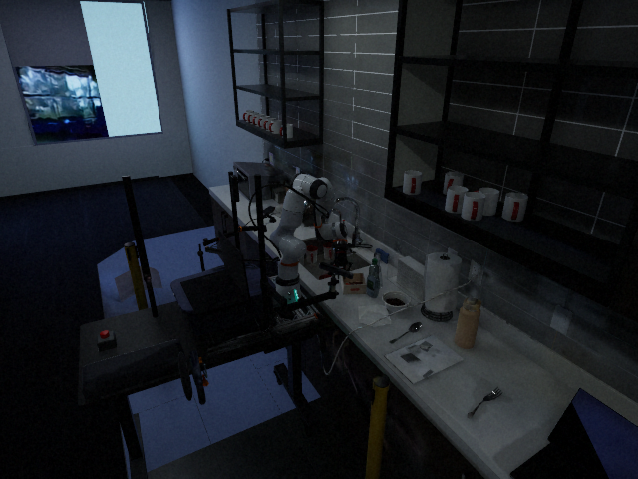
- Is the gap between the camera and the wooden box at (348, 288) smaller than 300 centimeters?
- Yep
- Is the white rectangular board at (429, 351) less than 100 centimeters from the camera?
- Nope
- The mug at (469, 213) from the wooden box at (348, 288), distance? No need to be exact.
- 90 centimeters
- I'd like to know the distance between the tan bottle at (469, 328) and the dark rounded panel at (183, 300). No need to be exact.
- 135 centimeters
